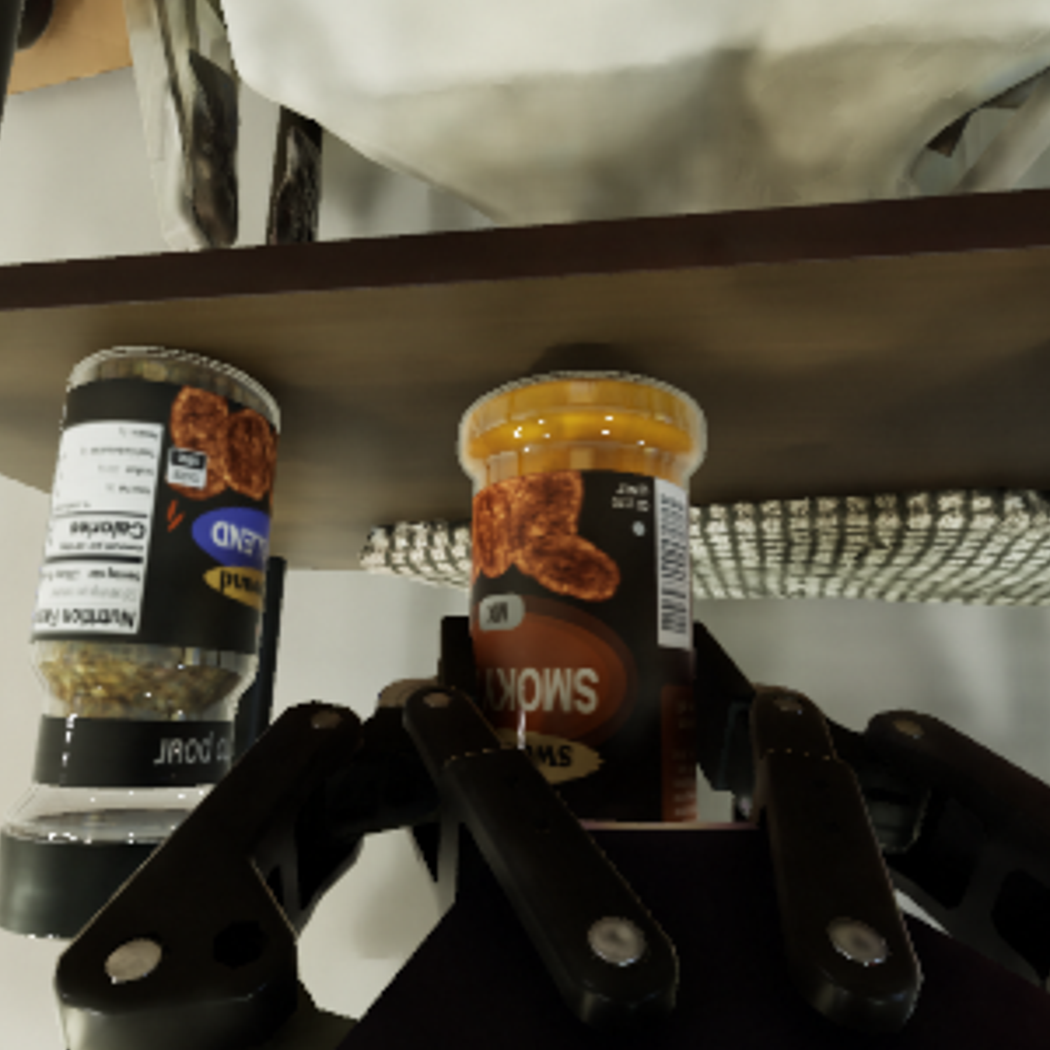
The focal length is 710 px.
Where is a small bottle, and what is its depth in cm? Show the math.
Position in the image: (152, 512)
Edges: (116, 842), (184, 354)
Size in pixels = sqrt((184 - 116)**2 + (842 - 354)**2) = 493 px
Physical size ~ 11.0 cm
Depth = focal length * physical size / size in pixels = 710 * 11.0 / 493 = 15.8 cm
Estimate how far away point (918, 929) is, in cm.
8.4
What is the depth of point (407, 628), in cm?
54.1
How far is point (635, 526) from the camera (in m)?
0.14
